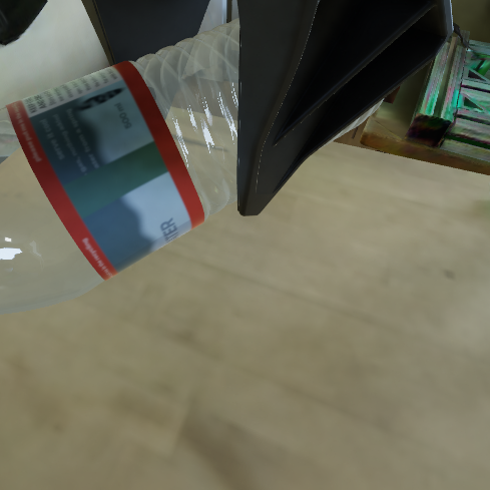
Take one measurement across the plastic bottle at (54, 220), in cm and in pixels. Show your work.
Real size ≈ 6.0 cm
Endpoints: (10, 103), (82, 294)
Size in the image = √((82 − 10)² + (294 − 103)²) = 204 px
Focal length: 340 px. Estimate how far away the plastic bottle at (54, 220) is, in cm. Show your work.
Depth = focal length × real size / size in the image = 340 × 6.0 / 204 = 10.0 cm
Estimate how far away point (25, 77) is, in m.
1.585
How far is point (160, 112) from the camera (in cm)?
9.7
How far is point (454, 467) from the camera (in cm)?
13.4
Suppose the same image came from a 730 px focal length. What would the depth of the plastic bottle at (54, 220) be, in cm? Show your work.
Depth = focal length × real size / size in the image = 730 × 6.0 / 204 = 21.5 cm
